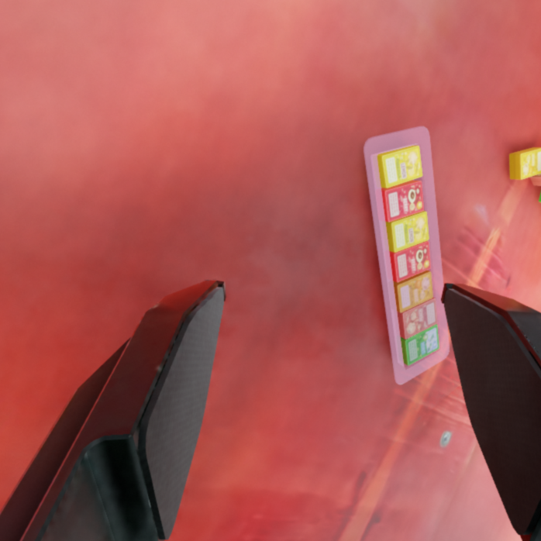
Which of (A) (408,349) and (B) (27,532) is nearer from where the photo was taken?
(B) (27,532)

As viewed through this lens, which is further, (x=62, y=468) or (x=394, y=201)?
(x=394, y=201)

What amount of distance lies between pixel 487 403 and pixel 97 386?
7.0cm

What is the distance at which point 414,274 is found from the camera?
0.222 meters

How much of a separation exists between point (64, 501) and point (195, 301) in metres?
0.041

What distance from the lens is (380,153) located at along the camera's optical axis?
0.202m

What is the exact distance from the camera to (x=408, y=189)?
207 millimetres

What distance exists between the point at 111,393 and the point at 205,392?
0.033 metres

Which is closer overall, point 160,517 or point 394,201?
point 160,517

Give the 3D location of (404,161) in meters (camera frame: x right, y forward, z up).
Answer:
(0.068, 0.202, 0.055)

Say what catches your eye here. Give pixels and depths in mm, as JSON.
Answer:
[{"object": "filled clear tray", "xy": [418, 292], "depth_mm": 226}, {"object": "small yellow box", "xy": [518, 163], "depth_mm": 242}]

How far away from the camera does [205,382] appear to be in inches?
3.72

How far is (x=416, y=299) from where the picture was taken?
0.743 ft

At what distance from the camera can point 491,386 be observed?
78mm

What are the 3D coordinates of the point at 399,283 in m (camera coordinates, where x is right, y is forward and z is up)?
(0.069, 0.220, -0.006)

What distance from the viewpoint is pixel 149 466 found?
2.49 inches

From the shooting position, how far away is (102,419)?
2.40 inches
